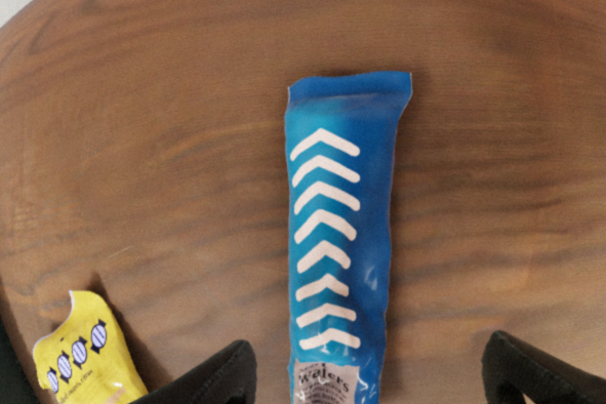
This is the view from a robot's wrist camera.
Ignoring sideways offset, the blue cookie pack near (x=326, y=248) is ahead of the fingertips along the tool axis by 3.3 centimeters.
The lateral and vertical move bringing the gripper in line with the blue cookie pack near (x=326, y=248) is 1.5 centimeters to the left and 1.7 centimeters up.
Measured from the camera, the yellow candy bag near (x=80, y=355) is 14.2 centimeters away.
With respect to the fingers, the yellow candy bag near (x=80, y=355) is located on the left.
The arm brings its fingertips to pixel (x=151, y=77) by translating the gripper 13.1 centimeters to the left, 9.0 centimeters up and 11.7 centimeters forward.
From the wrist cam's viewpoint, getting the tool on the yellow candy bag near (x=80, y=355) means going down.
